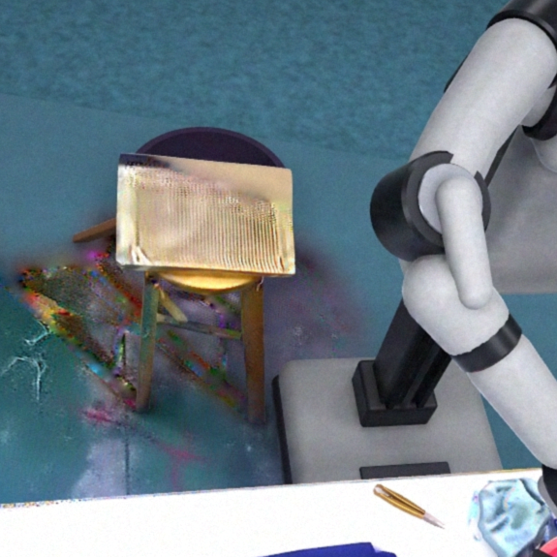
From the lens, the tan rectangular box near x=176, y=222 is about 4.9 feet away.
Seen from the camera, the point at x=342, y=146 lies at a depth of 8.4 feet.
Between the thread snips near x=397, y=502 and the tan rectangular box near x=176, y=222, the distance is 2.3 feet.
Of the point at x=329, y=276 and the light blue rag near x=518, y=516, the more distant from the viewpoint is the point at x=329, y=276.
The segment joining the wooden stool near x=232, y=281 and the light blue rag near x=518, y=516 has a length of 2.2 feet.
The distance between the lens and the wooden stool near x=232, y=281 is 4.8 feet.
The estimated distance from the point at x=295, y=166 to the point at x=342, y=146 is 0.6 feet.
